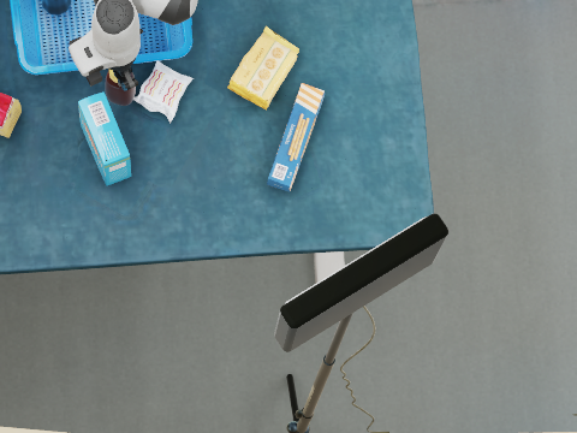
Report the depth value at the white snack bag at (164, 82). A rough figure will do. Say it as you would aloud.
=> four hundred forty-two centimetres
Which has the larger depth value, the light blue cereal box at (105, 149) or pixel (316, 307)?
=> the light blue cereal box at (105, 149)
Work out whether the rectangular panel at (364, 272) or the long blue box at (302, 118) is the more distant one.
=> the long blue box
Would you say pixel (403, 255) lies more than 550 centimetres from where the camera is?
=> no
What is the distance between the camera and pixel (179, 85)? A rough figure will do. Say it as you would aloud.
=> four hundred forty-three centimetres
